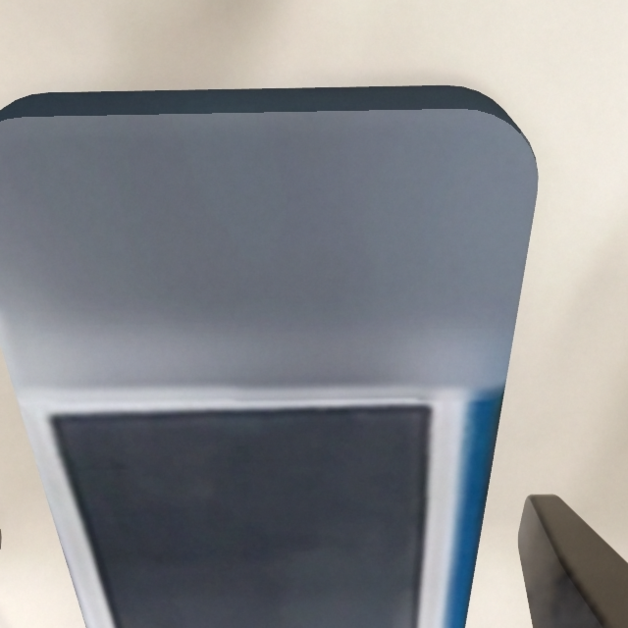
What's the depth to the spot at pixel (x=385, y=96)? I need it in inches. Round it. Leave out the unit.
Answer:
3
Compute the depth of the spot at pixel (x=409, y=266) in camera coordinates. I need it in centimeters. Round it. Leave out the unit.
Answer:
8
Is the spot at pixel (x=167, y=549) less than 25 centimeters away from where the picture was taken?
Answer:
yes
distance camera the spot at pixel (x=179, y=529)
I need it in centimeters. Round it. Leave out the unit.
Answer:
10
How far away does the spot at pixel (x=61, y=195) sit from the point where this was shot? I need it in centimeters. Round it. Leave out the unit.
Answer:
7
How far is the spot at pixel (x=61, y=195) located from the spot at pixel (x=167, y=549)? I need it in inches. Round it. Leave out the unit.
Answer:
2
